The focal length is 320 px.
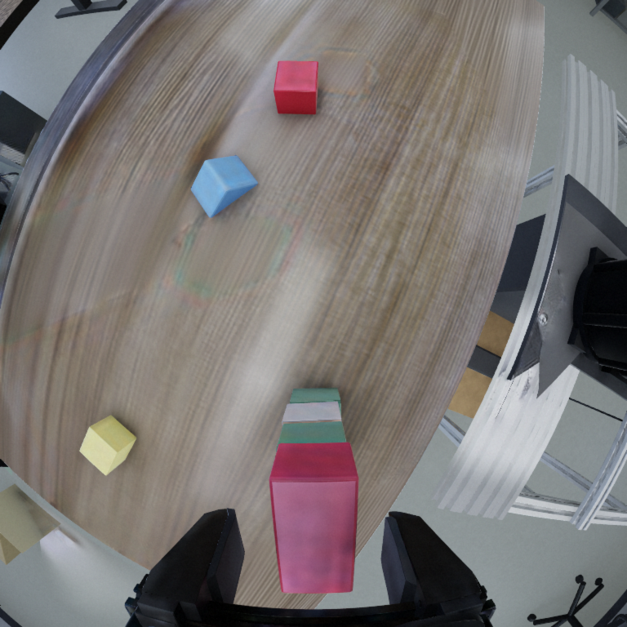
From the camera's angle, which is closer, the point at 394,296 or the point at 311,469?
the point at 311,469

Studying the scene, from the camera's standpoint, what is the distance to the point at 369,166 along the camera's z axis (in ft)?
0.68

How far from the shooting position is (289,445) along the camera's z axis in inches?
4.65

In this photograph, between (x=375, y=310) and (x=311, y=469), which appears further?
(x=375, y=310)

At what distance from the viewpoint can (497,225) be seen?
20.7cm

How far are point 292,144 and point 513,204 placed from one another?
6.91 inches

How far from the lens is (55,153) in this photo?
0.21 m

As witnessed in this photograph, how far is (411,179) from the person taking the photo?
207mm

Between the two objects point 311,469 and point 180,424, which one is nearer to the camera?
point 311,469

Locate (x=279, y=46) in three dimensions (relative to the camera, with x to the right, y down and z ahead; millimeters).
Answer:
(-29, -227, 204)

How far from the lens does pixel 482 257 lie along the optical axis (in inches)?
8.20

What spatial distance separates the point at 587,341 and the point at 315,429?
218 millimetres

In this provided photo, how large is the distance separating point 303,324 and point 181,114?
0.633ft

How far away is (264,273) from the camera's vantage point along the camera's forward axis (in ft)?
0.69

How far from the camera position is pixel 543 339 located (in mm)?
198

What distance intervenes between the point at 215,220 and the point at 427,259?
0.15m

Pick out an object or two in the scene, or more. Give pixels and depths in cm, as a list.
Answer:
- red cube (293,99): 18.5 cm
- red block (322,560): 9.3 cm
- yellow block (104,435): 18.7 cm
- green arch block (300,395): 19.3 cm
- blue triangular block (225,179): 19.0 cm

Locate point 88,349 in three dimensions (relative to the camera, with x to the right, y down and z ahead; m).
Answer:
(-0.180, 0.028, 0.212)
